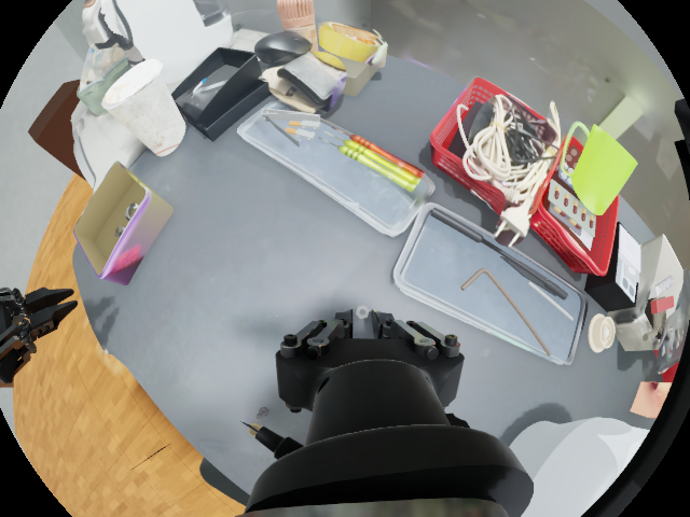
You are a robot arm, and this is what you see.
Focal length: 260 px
How far from the camera would you say the black open box @ (201, 102) is in centimeters? Tell me briefly.
Answer: About 28.9 centimeters.
How far from the camera would you say the clear tray @ (445, 257) is in centimeters? Tell me briefly.
Answer: About 24.5 centimeters.
How far from the camera would you say the yellow tape roll @ (366, 47) is in centimeters? Tell me briefly.
Answer: About 26.3 centimeters.
How far from the camera would you say point (588, 147) is in centimeters? Tell me briefly.
Answer: About 18.8 centimeters.
